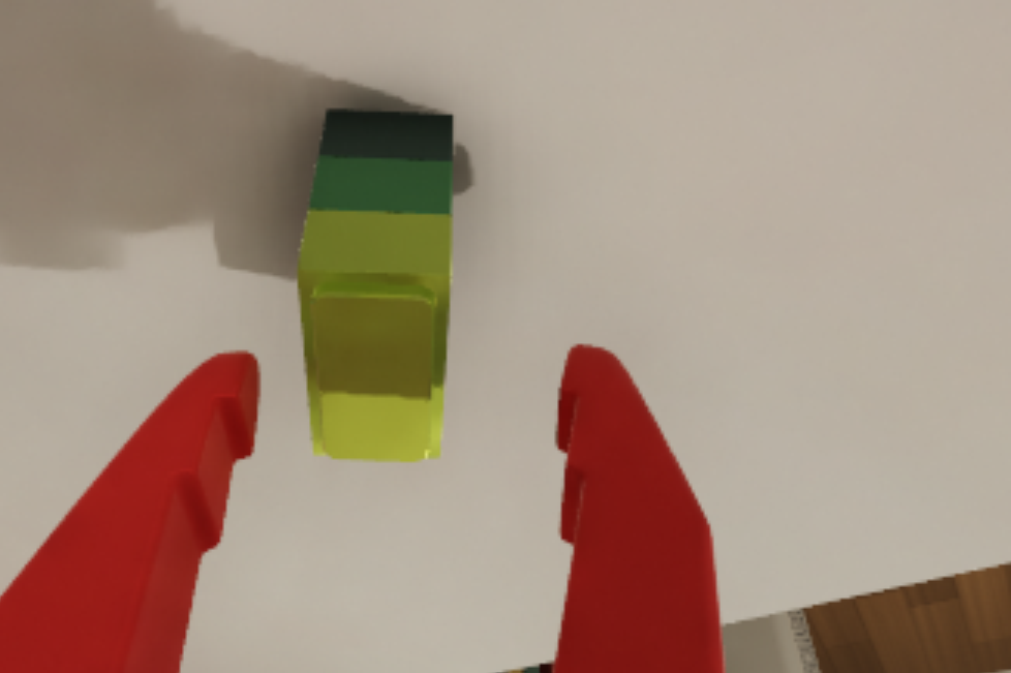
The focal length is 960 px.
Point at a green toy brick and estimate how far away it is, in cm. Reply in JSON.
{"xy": [355, 311], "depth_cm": 9.9}
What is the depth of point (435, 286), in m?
0.099
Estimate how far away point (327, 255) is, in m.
0.099
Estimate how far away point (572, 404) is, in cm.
9.9
